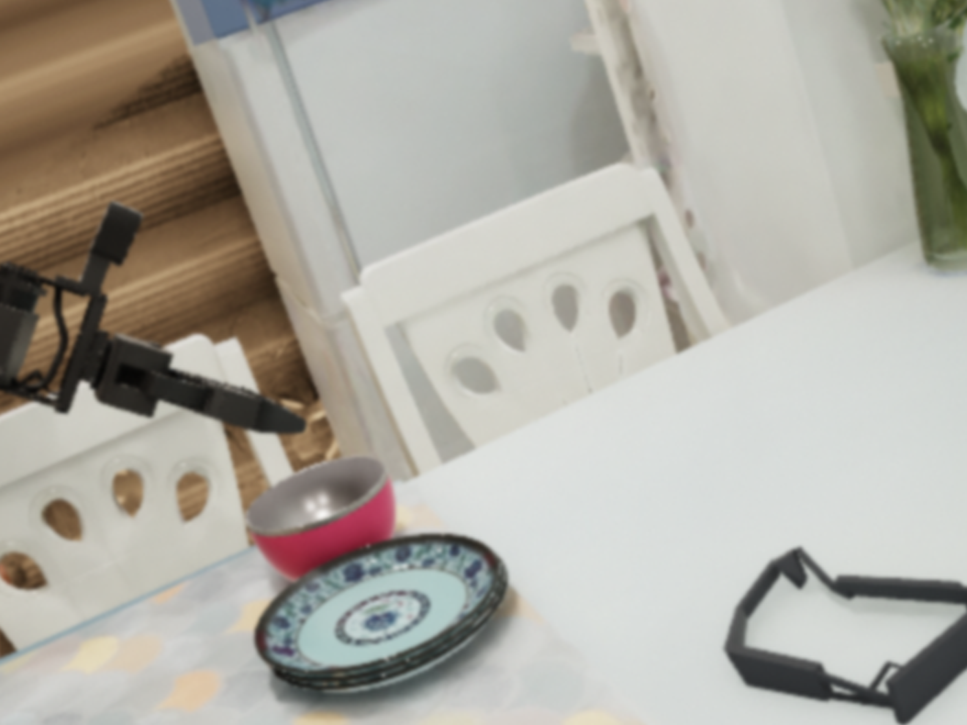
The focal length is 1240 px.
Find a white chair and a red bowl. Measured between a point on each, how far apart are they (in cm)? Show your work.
White chair: at (436, 284), depth ≈ 129.0 cm
Red bowl: at (304, 502), depth ≈ 106.7 cm
Offset in the image plane ≈ 22.6 cm
Depth offset = 129.0 − 106.7 = 22.3 cm
Distance = √(offset in the image plane² + depth offset²) = √(22.6² + 22.3²) = 31.7 cm
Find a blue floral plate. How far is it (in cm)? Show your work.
Pixel: (438, 574)
Opposite edges: (257, 653), (496, 557)
Size in the image = √((496 − 257)² + (653 − 557)²) = 258 px
Physical size ≈ 17.9 cm
Depth = focal length × physical size / size in the image = 1240 × 17.9 / 258 = 86.0 cm
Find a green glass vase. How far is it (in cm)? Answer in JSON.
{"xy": [961, 240], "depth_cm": 114.3}
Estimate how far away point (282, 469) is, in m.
1.25
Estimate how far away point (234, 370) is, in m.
1.25
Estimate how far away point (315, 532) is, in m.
0.95
